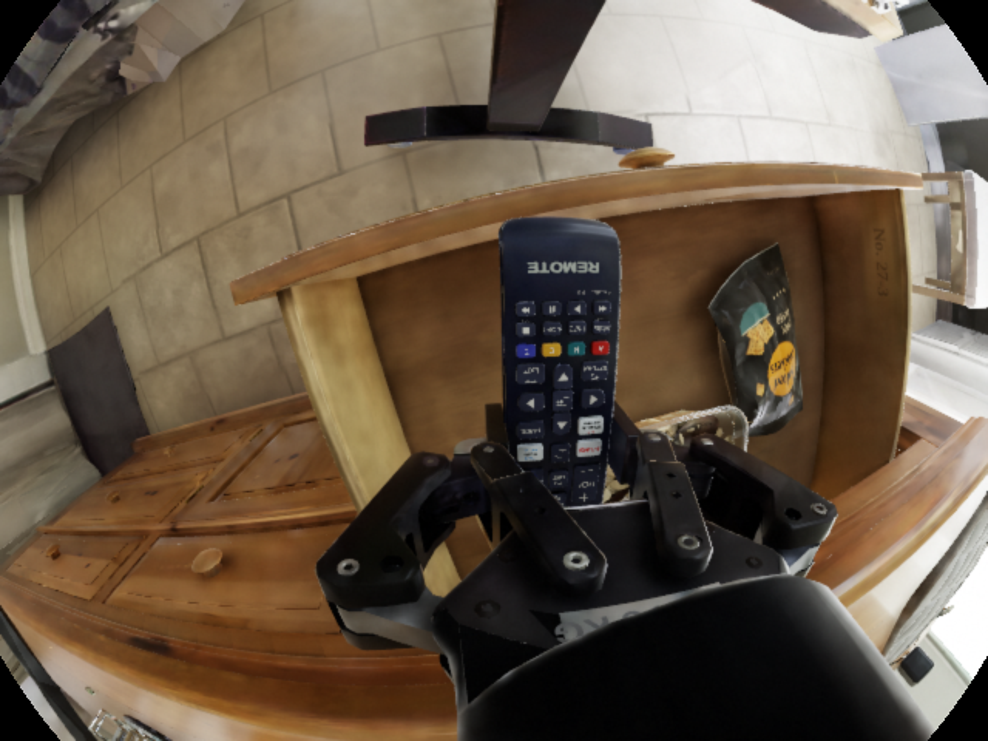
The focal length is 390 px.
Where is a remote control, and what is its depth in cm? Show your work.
Position in the image: (548, 385)
Edge pixels: (502, 362), (617, 362)
Size in the image = 617 - 502 = 115 px
True size ≈ 4.3 cm
Distance = focal length × true size / size in the image = 390 × 4.3 / 115 = 14.6 cm
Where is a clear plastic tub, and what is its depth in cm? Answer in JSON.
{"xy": [735, 425], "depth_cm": 29.7}
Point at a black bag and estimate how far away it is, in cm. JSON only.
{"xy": [757, 346], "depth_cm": 28.9}
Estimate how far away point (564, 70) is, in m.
0.409
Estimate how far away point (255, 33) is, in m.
0.665
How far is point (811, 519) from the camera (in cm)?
7.6
